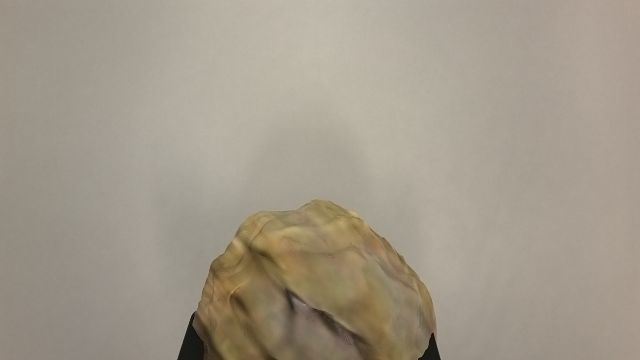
Looking at this photo, is point (426, 306) or point (198, 226) farther from where the picture was taken?
point (198, 226)
Which lies at a shorter distance from the camera: point (594, 86) or point (397, 303)?
point (397, 303)
Distance of point (496, 156) relative to point (426, 306) in centimeters? Just the number.
14.7
what's the real distance point (397, 303) to point (476, 302)
In centimeters, please. Just the number.
14.4
Determine whether point (496, 156) is positioned at a distance of less than 10 centimetres from the camera. Yes or no?
no
Say the depth of point (10, 296). In centimeters, please. Just the number.
19.8
